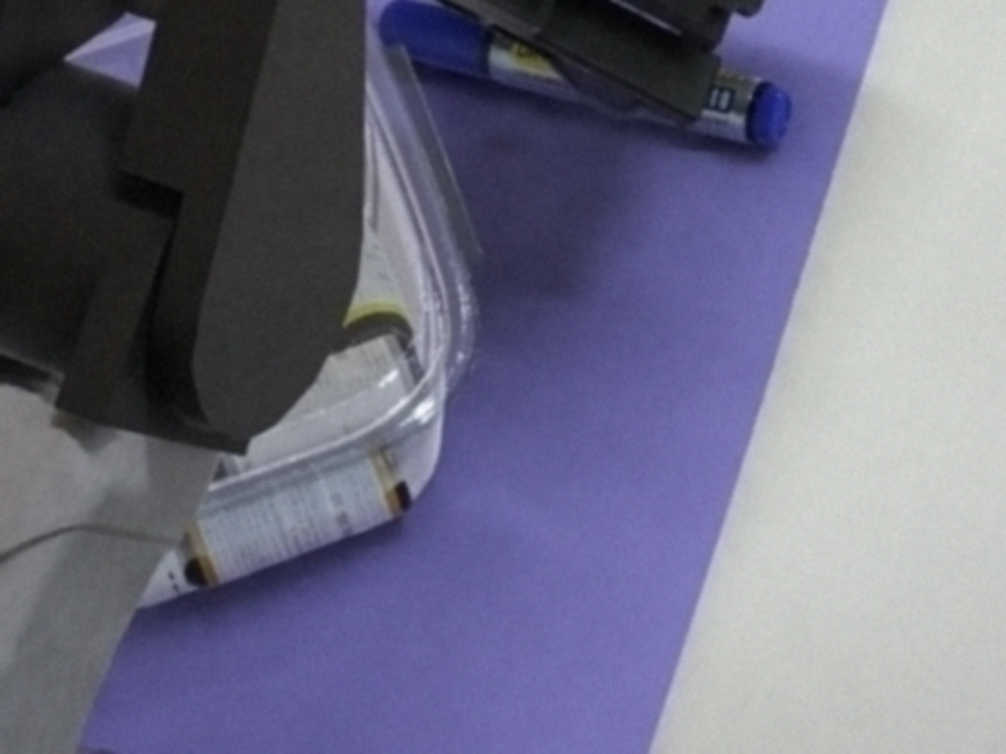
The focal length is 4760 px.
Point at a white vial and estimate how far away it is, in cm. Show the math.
Location: (354, 516)
Endpoints: (186, 579), (410, 496)
Size in pixels = sqrt((410 - 186)^2 + (579 - 496)^2) = 239 px
Real size ≈ 6.5 cm
Depth = focal length * real size / size in pixels = 4760 * 6.5 / 239 = 129.5 cm
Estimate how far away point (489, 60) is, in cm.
139.6
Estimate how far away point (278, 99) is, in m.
0.944
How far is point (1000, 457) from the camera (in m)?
1.298
